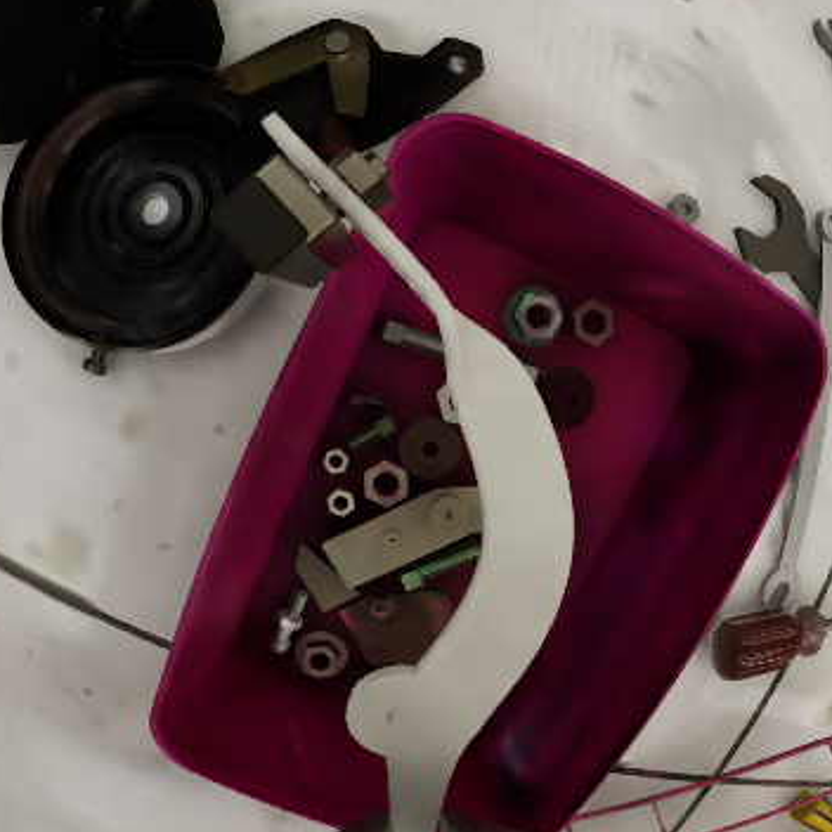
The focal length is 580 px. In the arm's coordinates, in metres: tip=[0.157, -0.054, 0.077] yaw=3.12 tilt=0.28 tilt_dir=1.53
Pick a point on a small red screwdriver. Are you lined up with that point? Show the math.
Small red screwdriver: pixel (757, 651)
Spot straight below the gripper: (406, 633)
Gap right in the picture ≈ 0.144 m
Gap up in the picture ≈ -0.010 m
Picture right, in the arm's axes = (cos(yaw), sin(yaw)) = (cos(3.12), sin(3.12)) = (-1.000, 0.022)
Picture up, in the arm's axes = (-sin(yaw), cos(yaw)) = (-0.022, -1.000)
Move = gap right * picture right + gap up * picture up = 0.144 * (-1.000, 0.022) + (-0.010) * (-0.022, -1.000) = (-0.144, 0.013) m
Goal = tip + move = (0.157, -0.054) + (-0.144, 0.013) = (0.013, -0.041) m
Length of the move = sqrt((-0.144)^2 + 0.013^2) = 0.145 m
Lined up (within 0.02 m)? 0.145 >= 0.02, so no
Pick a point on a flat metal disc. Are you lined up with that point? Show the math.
Flat metal disc: pixel (452, 450)
Spot straight below the gripper: (406, 633)
Gap right in the picture ≈ 0.015 m
Gap up in the picture ≈ 0.072 m
Picture right, in the arm's axes = (cos(yaw), sin(yaw)) = (cos(3.12), sin(3.12)) = (-1.000, 0.022)
Picture up, in the arm's axes = (-sin(yaw), cos(yaw)) = (-0.022, -1.000)
Move = gap right * picture right + gap up * picture up = 0.015 * (-1.000, 0.022) + 0.072 * (-0.022, -1.000) = (-0.017, -0.072) m
Goal = tip + move = (0.157, -0.054) + (-0.017, -0.072) = (0.140, -0.126) m
Length of the move = sqrt((-0.017)^2 + (-0.072)^2) = 0.074 m
Lined up (within 0.02 m)? 0.074 >= 0.02, so no
